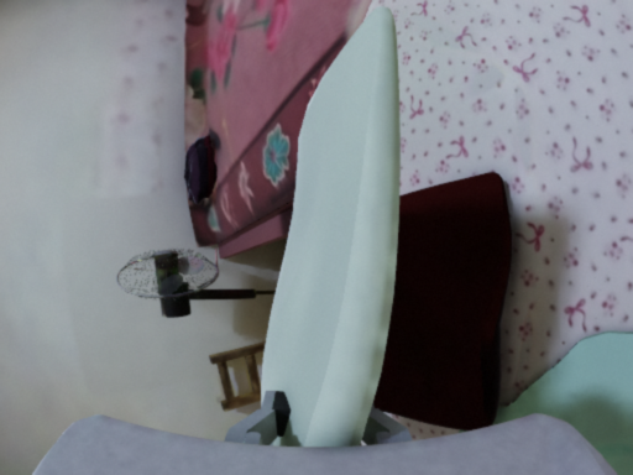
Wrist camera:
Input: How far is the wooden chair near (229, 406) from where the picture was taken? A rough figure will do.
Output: 134 cm
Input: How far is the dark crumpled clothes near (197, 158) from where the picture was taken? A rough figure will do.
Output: 129 cm
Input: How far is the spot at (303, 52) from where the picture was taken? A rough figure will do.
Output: 64 cm
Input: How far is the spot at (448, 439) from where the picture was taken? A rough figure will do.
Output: 9 cm
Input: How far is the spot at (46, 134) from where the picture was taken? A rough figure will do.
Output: 110 cm
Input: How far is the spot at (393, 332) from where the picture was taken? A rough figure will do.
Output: 31 cm
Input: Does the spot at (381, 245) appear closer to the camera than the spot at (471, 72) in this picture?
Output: yes
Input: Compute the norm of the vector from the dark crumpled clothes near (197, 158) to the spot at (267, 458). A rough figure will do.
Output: 139 cm
